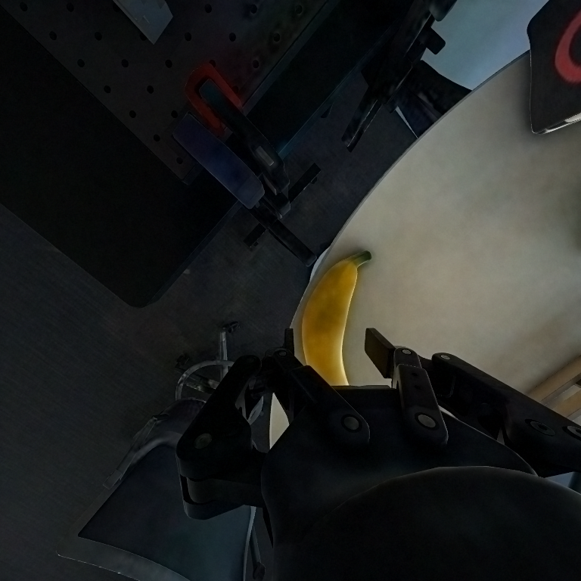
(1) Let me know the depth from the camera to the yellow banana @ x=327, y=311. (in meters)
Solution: Somewhere near 0.163 m.
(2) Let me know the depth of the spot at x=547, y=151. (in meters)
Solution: Somewhere near 0.177 m.
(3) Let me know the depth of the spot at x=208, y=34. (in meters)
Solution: Somewhere near 0.159 m.
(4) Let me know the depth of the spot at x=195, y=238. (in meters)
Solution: Somewhere near 0.205 m.
